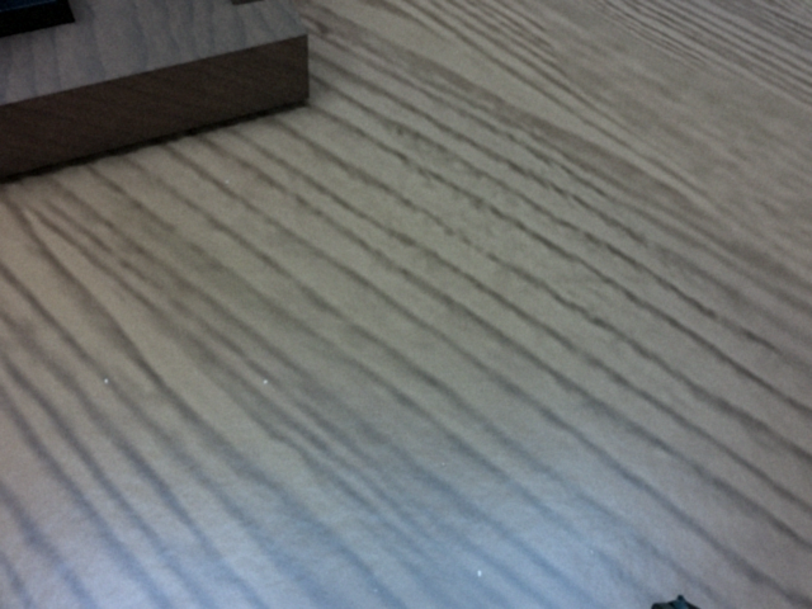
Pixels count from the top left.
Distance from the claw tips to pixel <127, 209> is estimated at 12.8 centimeters.
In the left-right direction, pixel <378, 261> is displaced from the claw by 0.9 centimeters to the right.
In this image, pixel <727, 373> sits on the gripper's right.
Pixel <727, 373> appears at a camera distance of 17.5 centimeters.
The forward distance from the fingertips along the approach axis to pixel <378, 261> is 10.3 centimeters.
